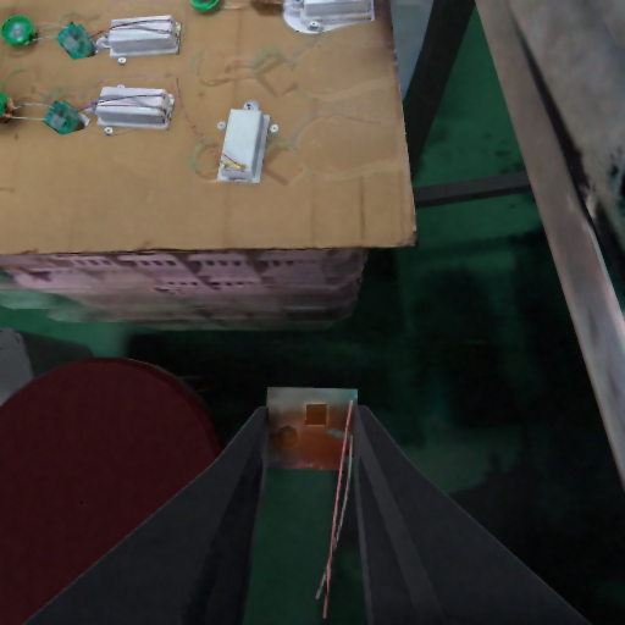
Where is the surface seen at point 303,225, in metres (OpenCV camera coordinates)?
(-0.007, -0.066, 0.274)

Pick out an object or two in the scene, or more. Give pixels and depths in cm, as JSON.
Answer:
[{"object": "small orange circuit board", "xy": [316, 421], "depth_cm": 11.4}]

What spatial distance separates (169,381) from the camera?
399 mm

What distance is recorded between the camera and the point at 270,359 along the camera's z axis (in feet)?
2.811

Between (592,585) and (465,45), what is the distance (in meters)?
1.344

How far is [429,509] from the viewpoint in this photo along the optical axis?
2.50 inches

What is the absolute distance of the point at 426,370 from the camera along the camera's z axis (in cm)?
82.9

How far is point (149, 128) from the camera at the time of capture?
0.301 meters

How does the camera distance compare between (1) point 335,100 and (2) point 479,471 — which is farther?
(2) point 479,471

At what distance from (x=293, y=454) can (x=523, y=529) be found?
2.857 feet

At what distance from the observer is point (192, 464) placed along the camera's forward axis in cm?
37.5

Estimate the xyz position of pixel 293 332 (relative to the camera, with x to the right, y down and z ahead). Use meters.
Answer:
(-0.046, 0.049, 0.868)

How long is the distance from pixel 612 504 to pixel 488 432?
0.273 metres

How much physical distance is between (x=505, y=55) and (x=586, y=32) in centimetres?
5.4

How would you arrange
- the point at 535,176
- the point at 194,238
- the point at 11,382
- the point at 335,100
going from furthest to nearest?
the point at 11,382
the point at 335,100
the point at 194,238
the point at 535,176

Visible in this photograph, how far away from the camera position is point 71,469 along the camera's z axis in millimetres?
382

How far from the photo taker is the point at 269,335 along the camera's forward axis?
0.870 meters

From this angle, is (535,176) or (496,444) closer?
(535,176)
